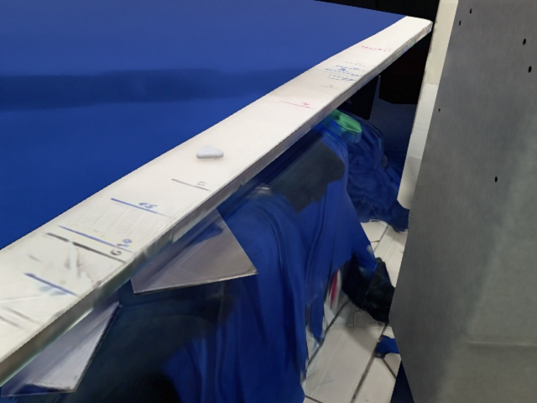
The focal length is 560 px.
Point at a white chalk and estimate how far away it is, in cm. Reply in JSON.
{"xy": [211, 149], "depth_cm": 55.8}
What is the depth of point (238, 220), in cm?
104.0
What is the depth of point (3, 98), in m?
0.651
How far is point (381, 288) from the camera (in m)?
1.748
